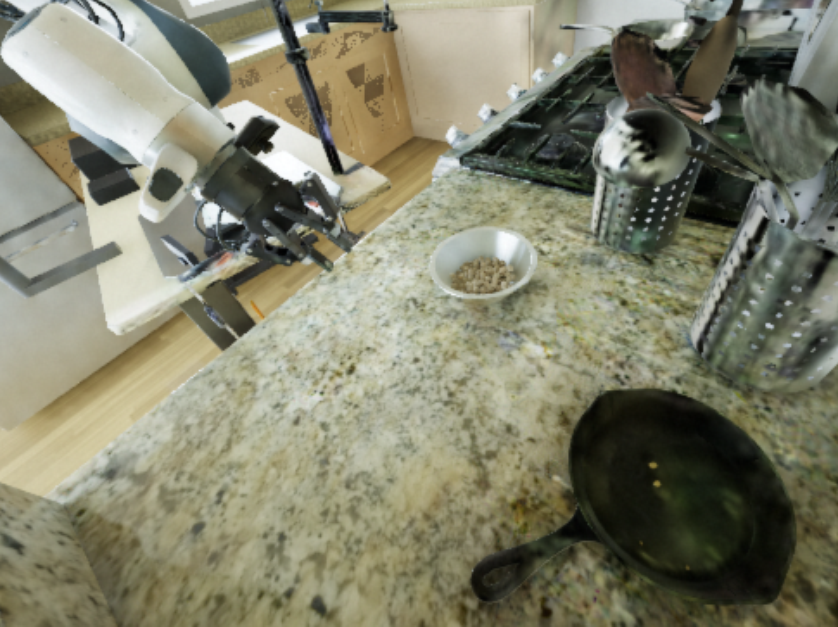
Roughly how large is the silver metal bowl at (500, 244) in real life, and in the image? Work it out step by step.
Actual span ≈ 13.8 cm
Opposite edges: (430, 265), (537, 265)
Span in the image = 537 - 430 = 107 px
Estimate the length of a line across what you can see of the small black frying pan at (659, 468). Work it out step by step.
Actual span ≈ 14.7 cm
Opposite edges: (633, 573), (635, 388)
Span in the image = sqrt((635 - 633)^2 + (573 - 388)^2) = 185 px
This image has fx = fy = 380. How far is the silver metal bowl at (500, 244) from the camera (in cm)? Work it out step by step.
Distance from the camera = focal length * actual span / span in the image = 380 * 13.8 / 107 = 49.0 cm
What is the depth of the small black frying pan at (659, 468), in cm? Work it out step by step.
Distance from the camera = focal length * actual span / span in the image = 380 * 14.7 / 185 = 30.2 cm
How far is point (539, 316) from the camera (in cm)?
47.6
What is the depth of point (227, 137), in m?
0.405
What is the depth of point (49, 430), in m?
1.563
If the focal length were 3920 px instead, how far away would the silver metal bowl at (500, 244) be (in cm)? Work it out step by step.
Distance from the camera = focal length * actual span / span in the image = 3920 * 13.8 / 107 = 505.6 cm
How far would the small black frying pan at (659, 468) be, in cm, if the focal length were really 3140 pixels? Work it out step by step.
Distance from the camera = focal length * actual span / span in the image = 3140 * 14.7 / 185 = 249.5 cm
